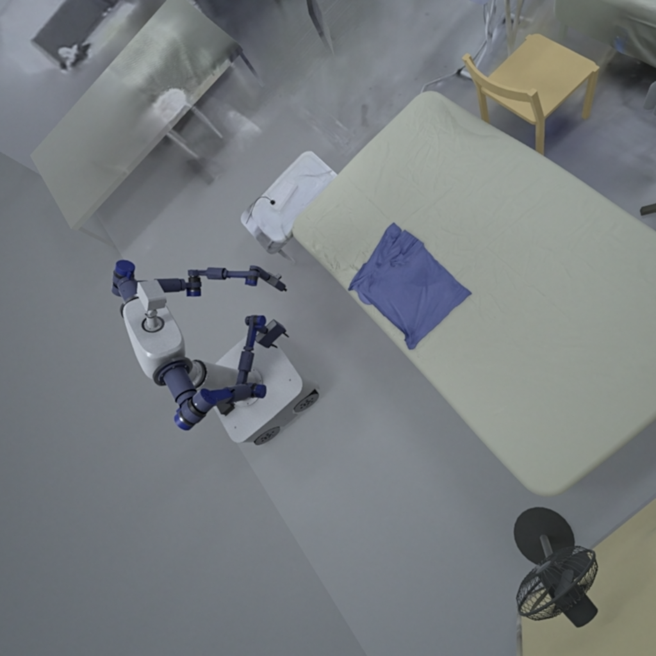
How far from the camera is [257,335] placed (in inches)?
92.54

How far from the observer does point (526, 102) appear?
2.44 metres

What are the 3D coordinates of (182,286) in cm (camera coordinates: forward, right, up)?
(230.8, -75.9, 21.5)

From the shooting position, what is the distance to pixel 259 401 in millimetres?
2712

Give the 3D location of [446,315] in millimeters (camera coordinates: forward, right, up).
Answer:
(2244, 602, 63)

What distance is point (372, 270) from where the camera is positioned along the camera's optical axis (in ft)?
8.06

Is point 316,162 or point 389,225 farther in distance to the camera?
point 316,162

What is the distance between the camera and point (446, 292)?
7.437ft

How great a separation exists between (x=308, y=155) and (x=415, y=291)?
4.382 ft

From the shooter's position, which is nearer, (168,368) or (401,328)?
(168,368)

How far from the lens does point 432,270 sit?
2.33 meters

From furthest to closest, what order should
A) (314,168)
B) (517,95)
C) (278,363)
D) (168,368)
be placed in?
(314,168)
(278,363)
(517,95)
(168,368)

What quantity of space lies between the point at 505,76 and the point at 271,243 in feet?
5.57

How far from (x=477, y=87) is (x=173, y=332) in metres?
2.19

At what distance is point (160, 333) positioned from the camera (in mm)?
1832

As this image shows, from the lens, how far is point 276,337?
2.38 m

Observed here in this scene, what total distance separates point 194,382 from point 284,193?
1.44 m
